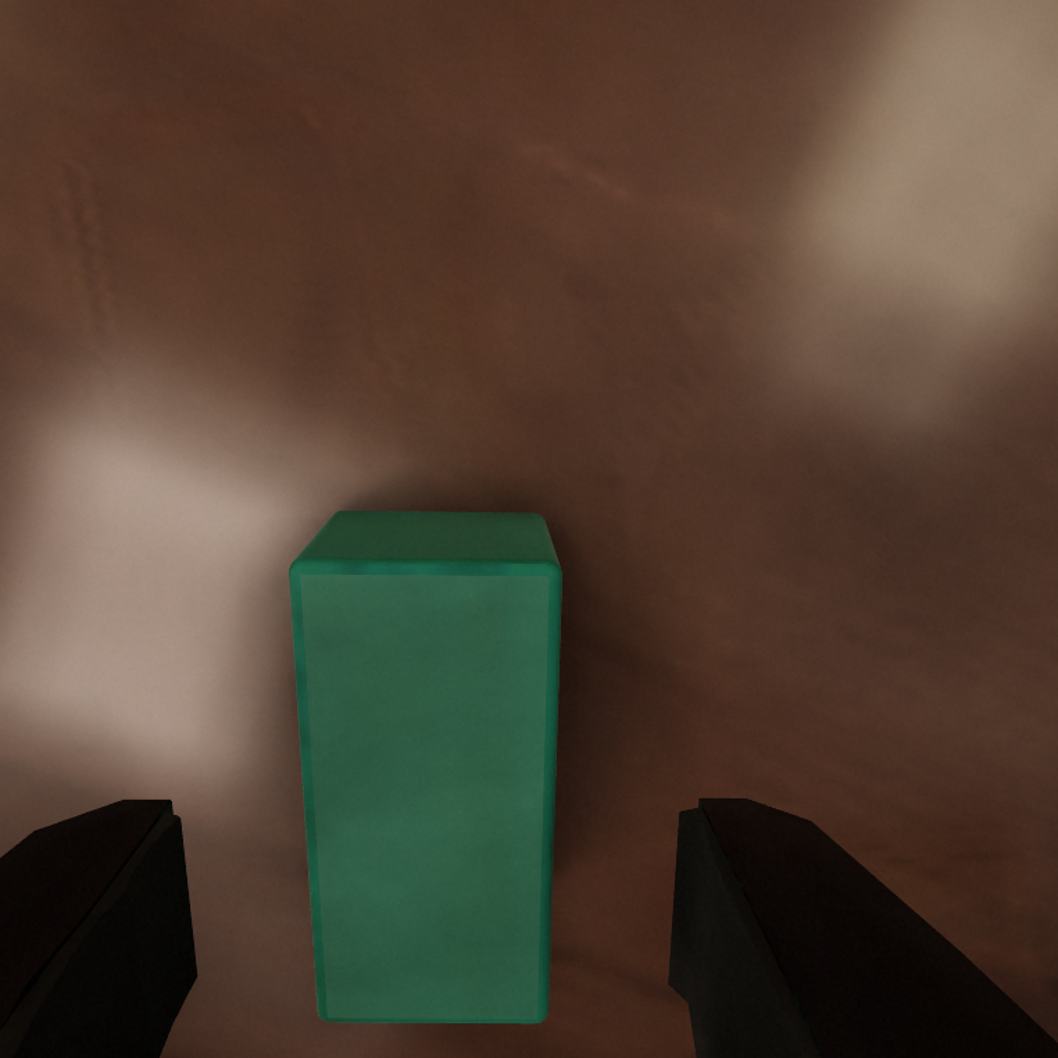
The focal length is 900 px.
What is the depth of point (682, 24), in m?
0.106
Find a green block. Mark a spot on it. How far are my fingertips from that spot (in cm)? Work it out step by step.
Where the fingertips would meet: pixel (437, 887), depth ≈ 9.5 cm
Green block: pixel (475, 646), depth ≈ 9.8 cm
Ahead = object depth − fingertip depth = 9.8 − 9.5 = 0.3 cm
Right of the fingertips ≈ 0.4 cm
Down from the fingertips ≈ -2.5 cm
Straight-line distance = √(ahead² + right² + down²) = √(0.3² + 0.4² + (-2.5)²) = 2.5 cm
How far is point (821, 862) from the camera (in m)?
0.078
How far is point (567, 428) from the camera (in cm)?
11.9
